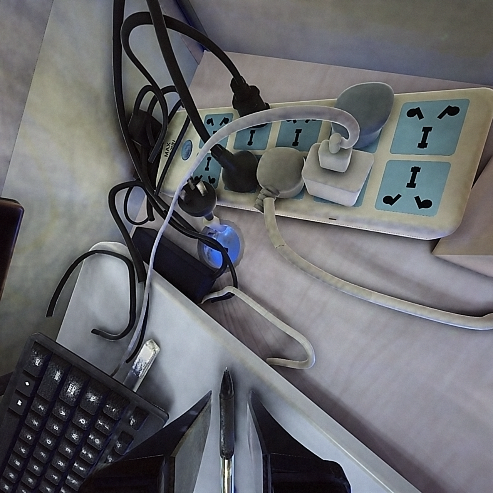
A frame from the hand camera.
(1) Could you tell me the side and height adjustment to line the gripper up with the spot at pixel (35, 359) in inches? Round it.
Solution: left 6 inches, up 1 inch
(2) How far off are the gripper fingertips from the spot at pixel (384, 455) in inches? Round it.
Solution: approx. 5 inches
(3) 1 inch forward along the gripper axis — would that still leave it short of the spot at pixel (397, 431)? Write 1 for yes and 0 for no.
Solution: 0
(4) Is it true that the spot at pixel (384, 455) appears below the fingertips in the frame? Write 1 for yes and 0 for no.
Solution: 1
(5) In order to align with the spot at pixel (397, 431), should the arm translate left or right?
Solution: right
